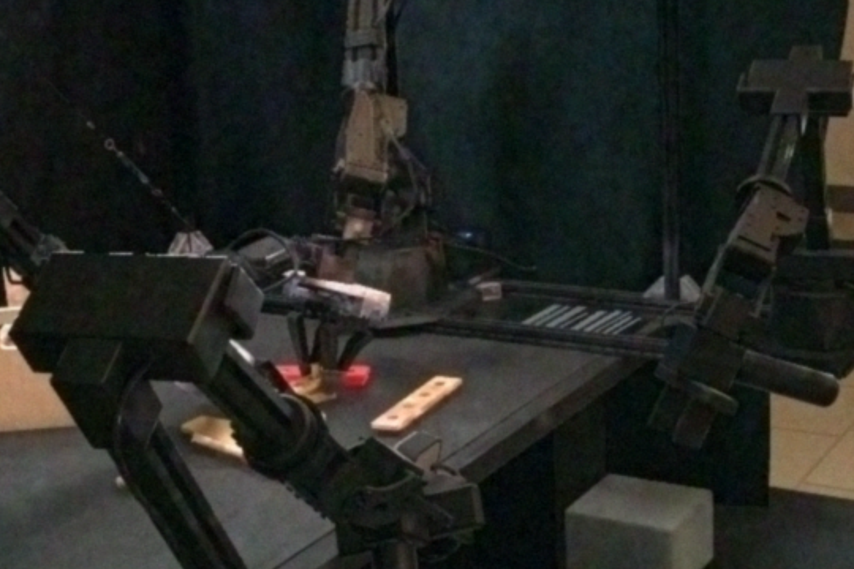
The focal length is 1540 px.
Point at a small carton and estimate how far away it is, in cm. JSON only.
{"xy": [669, 528], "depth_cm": 165.2}
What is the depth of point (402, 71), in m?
2.052
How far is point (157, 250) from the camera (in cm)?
220.1
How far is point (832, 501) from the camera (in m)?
1.901
